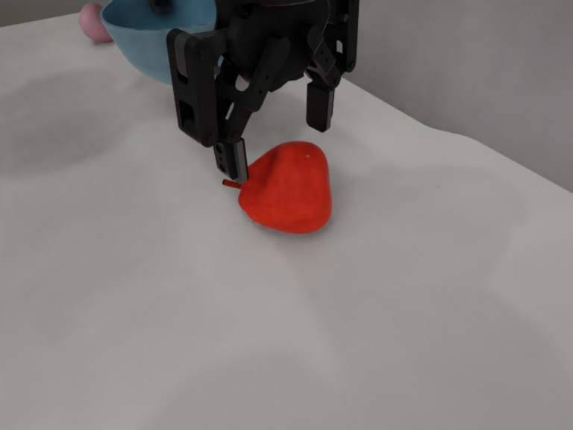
1. Camera-wise, point (190, 156) or the red round fruit at pixel (293, 207), which is closer? Reply in plain English.
Looks like the red round fruit at pixel (293, 207).
2. At what distance from the camera does point (52, 422) appear? Reply in plain English.
It's roughly 21.4 centimeters from the lens.
3. Can you tell me whether point (29, 110) or point (187, 127) is closer to the camera? Reply in plain English.
It looks like point (187, 127) is nearer.
4. So how far away from us is point (223, 241) in this picture? Reply in plain English.
Roughly 31.1 centimeters from the viewpoint.
